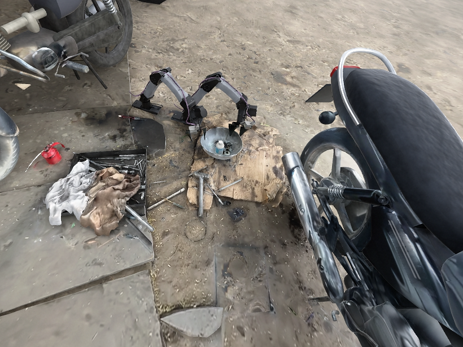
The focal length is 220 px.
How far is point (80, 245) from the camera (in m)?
1.03
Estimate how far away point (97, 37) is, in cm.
146.5
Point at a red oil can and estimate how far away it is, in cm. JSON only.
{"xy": [52, 152], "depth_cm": 122.0}
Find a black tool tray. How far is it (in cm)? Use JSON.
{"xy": [109, 153], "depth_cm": 132.9}
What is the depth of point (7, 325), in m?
0.84
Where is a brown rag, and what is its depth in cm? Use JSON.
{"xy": [108, 201], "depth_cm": 109.3}
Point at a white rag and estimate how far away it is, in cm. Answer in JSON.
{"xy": [66, 195], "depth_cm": 107.2}
